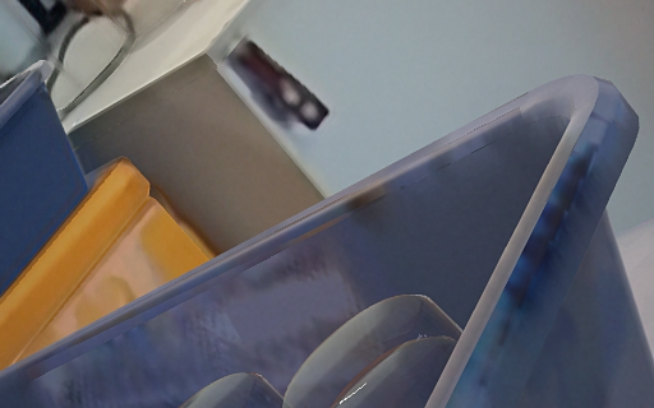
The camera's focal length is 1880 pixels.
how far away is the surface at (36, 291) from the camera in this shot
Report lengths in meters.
1.97

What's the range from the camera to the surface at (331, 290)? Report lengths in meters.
0.60

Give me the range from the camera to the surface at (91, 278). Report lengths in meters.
2.04

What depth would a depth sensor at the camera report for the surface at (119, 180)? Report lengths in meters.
2.10

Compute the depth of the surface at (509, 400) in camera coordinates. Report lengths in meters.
0.42

